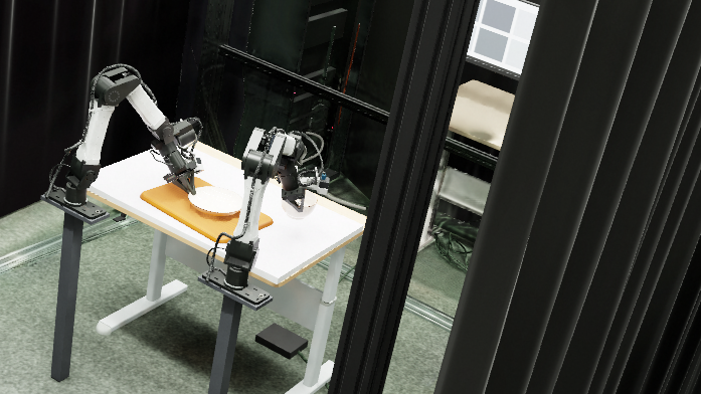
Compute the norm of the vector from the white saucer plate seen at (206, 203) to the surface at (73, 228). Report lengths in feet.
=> About 1.4 ft.
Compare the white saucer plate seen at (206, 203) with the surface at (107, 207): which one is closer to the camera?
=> I'd say the white saucer plate seen at (206, 203).
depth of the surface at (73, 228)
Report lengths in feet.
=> It's 11.3 ft away.
